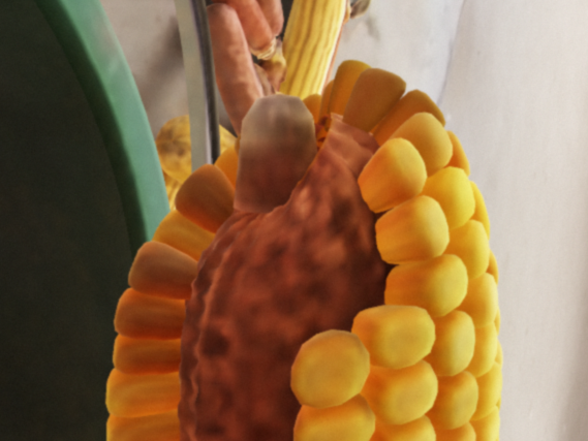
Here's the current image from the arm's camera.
Is the spot at pixel [176, 388] at a shallower depth than the spot at pixel [68, 160]? (yes/no)
Answer:
yes
How much distance separates the camera from the spot at pixel [459, 294] in inches? Just the number.
Answer:
3.5
What depth would a depth sensor at the camera report for the spot at pixel [142, 380] in inches? Just the number.
Answer:
4.0
What's the distance from my viewpoint to the spot at pixel [319, 159] in inches? Just the number.
Answer:
3.8
Estimate the true distance between the spot at pixel [176, 388] and the spot at pixel [59, 358]. Measure in inches. Just the number.
Answer:
7.0
